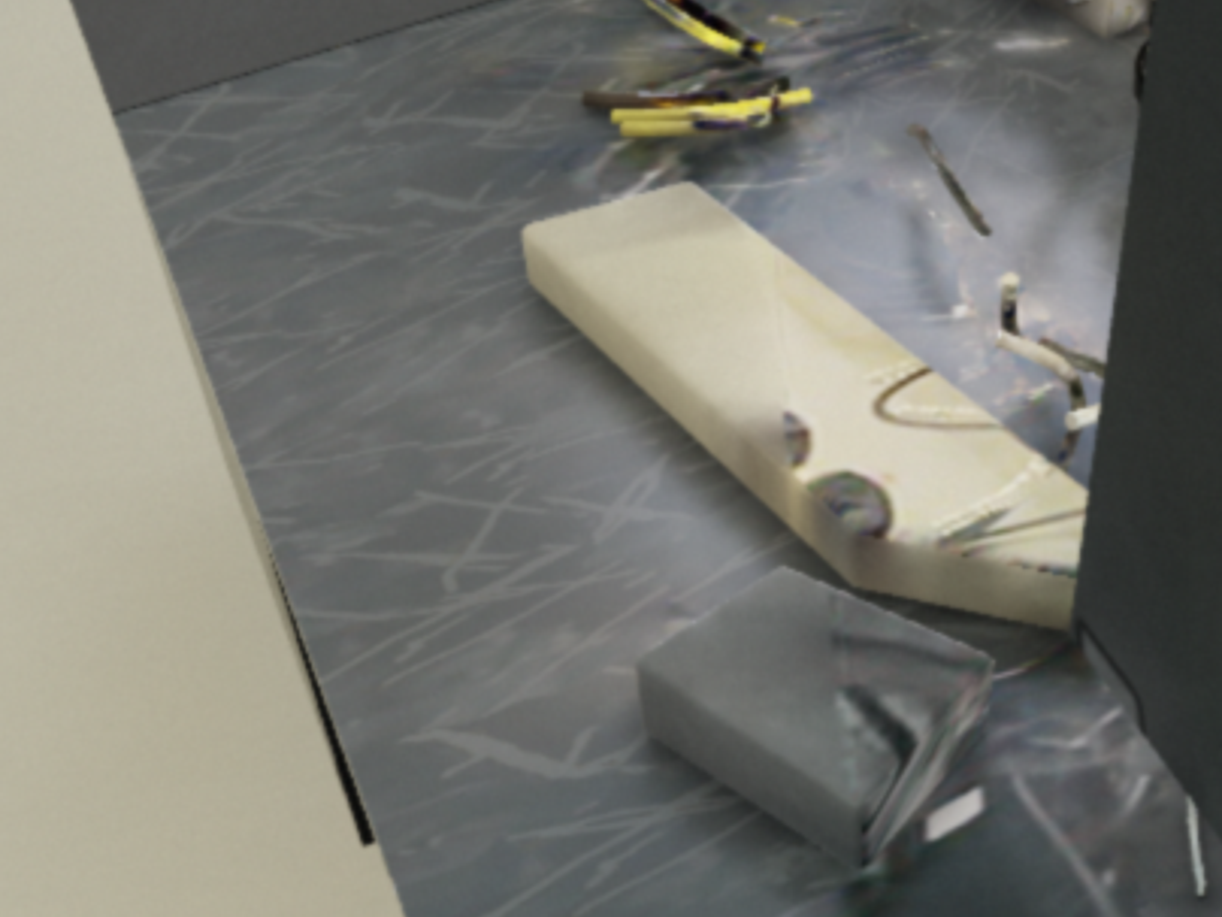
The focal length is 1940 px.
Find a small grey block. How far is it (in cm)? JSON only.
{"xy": [827, 730], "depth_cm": 61.0}
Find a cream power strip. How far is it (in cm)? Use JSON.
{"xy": [990, 543], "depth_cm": 66.4}
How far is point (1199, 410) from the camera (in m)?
0.45
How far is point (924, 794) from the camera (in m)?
0.63
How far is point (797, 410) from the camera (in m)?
0.72
